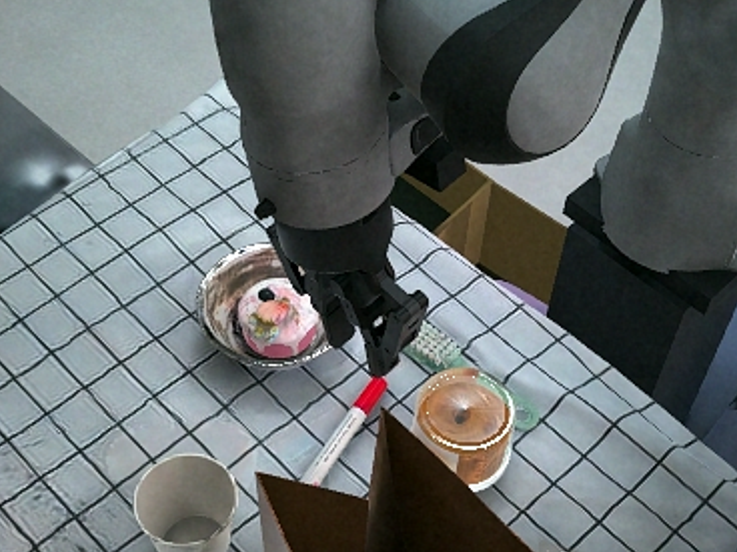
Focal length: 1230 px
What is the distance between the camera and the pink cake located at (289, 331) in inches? 41.4 inches
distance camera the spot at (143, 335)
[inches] 43.0 inches
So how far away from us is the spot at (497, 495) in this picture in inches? 39.6 inches
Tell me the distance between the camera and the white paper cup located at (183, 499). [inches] 37.8 inches
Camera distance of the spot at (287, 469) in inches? 39.9 inches
